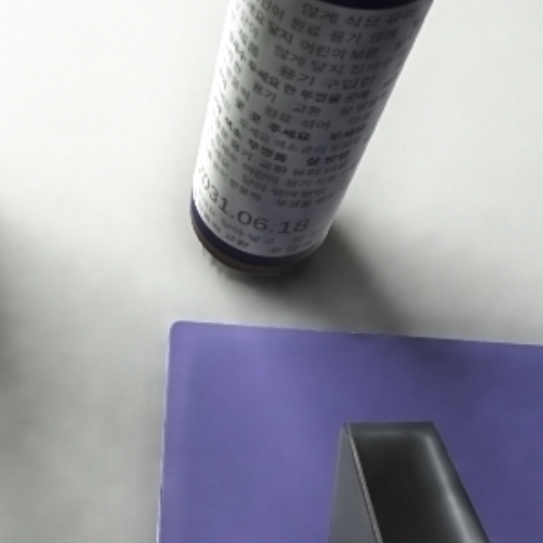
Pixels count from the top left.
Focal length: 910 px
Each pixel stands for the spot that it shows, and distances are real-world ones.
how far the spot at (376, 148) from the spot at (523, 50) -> 4.0 centimetres
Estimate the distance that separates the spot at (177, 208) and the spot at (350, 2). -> 6.0 centimetres
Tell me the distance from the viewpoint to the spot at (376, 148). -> 15.7 centimetres
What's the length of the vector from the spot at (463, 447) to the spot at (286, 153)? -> 4.9 centimetres
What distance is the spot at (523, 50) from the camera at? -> 17.5 centimetres
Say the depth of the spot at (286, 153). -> 11.2 centimetres
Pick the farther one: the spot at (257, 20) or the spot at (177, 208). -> the spot at (177, 208)
